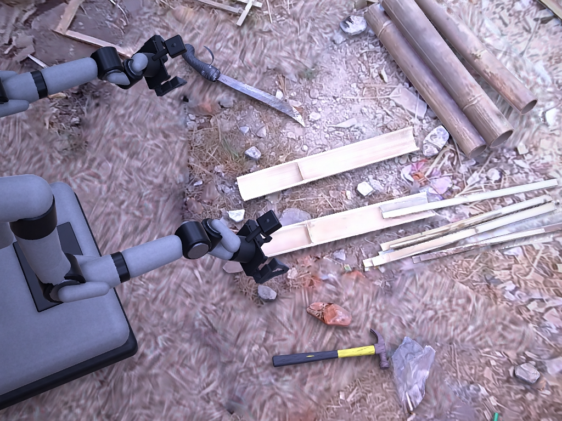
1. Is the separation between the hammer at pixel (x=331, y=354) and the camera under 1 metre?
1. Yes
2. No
2
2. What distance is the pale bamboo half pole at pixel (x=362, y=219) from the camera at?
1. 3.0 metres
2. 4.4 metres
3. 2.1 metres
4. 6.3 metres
1
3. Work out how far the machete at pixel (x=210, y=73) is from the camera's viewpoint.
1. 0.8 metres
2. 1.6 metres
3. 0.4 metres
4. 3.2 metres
4
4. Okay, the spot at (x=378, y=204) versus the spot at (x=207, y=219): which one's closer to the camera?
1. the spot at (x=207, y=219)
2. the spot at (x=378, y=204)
1
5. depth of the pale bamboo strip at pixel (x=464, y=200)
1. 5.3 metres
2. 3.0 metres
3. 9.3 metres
2
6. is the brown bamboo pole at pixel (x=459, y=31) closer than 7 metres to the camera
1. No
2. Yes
2
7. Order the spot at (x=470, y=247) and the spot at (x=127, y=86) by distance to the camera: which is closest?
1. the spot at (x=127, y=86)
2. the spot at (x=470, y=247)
1
